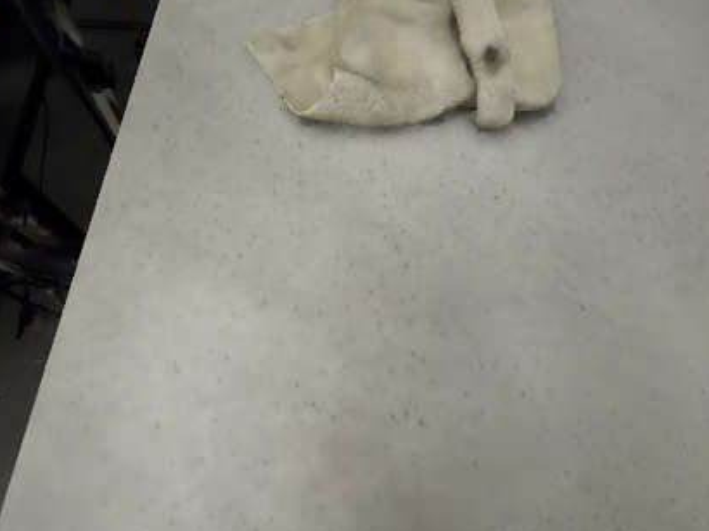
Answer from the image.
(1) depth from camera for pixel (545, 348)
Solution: Around 0.264 m.
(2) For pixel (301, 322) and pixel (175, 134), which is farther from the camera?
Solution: Pixel (175, 134).
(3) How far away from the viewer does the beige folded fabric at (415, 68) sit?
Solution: Around 0.319 m.
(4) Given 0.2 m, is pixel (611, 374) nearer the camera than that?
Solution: No.
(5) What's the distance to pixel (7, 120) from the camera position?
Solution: Around 0.315 m.
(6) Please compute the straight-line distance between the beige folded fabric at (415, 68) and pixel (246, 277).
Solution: Around 0.205 m.
